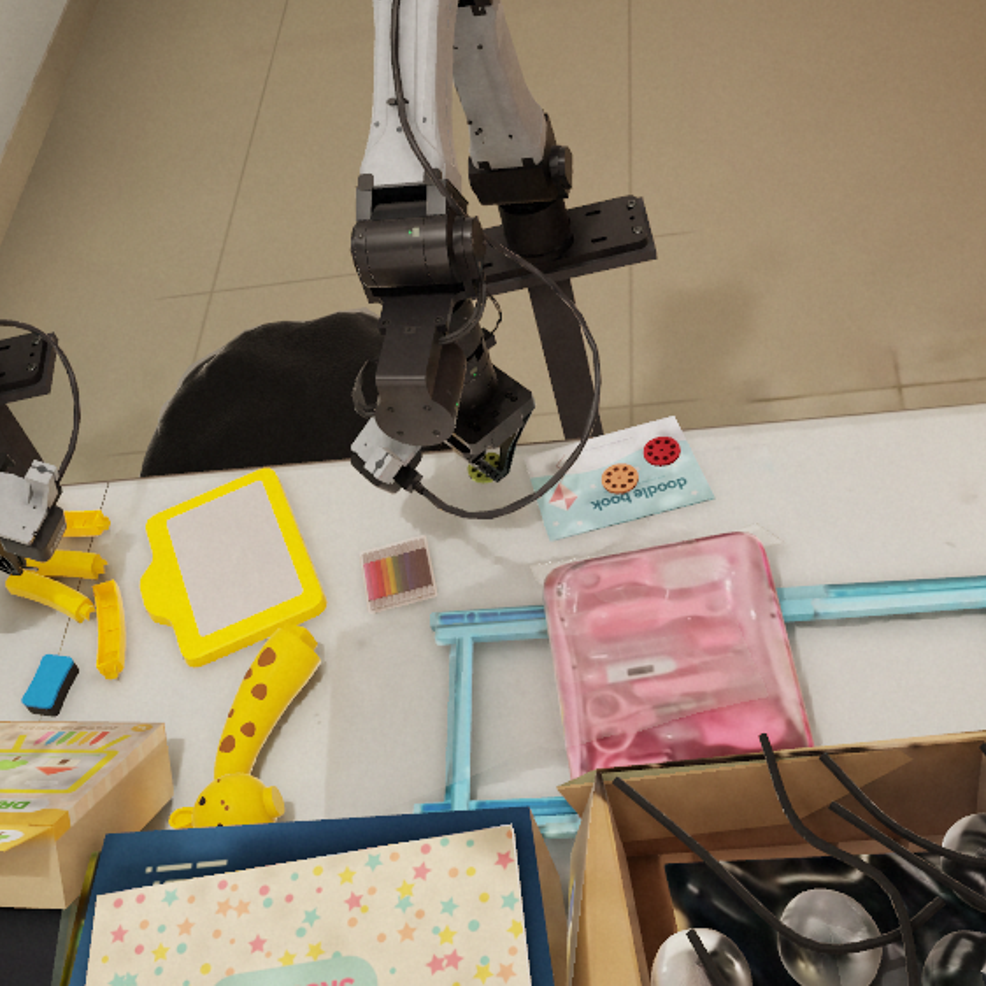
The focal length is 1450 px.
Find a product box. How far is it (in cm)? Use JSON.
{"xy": [25, 776], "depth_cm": 102.8}
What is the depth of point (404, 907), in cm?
88.4
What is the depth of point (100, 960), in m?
0.916
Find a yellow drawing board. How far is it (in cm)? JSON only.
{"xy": [257, 558], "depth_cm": 123.3}
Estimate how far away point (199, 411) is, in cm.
168.9
